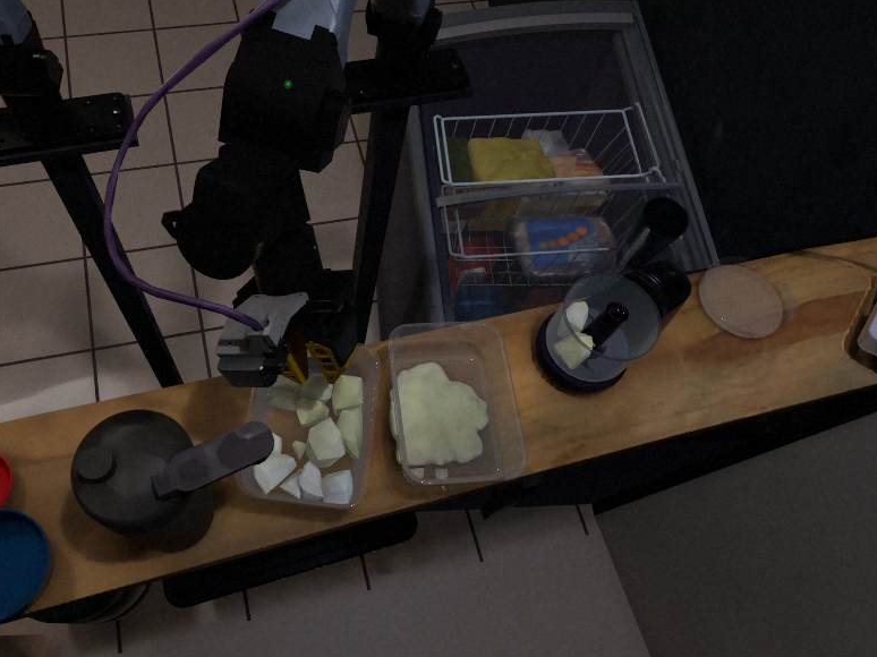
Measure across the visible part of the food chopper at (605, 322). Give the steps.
Actual size ≈ 17.2 cm
Edge pixels: (549, 379), (667, 261)
Apparent size = √((667 - 549)² + (379 - 261)²) = 167 px
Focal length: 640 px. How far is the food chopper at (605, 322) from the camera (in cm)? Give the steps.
Depth = focal length × actual size / apparent size = 640 × 17.2 / 167 = 65.9 cm
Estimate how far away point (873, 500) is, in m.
0.953
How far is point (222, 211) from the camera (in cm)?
41.2
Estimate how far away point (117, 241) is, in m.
1.035
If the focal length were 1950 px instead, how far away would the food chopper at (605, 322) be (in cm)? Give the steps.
Depth = focal length × actual size / apparent size = 1950 × 17.2 / 167 = 200.8 cm
